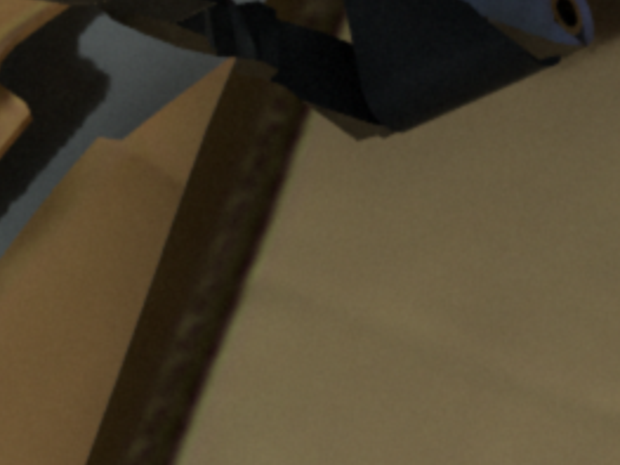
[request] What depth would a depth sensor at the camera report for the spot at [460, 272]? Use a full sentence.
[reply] Relative to the camera, the spot at [460, 272] sits at a depth of 656 millimetres.
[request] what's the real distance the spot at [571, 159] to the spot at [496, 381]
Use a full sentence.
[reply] The estimated distance from the spot at [496, 381] to the spot at [571, 159] is 34 millimetres.
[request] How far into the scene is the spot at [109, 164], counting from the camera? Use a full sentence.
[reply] The estimated depth of the spot at [109, 164] from the camera is 711 millimetres.
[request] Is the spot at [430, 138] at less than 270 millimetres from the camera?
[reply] No
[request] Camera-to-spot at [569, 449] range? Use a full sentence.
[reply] The spot at [569, 449] is at a depth of 646 millimetres.
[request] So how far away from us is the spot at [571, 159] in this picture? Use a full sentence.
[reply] The distance from the camera to the spot at [571, 159] is 660 millimetres.
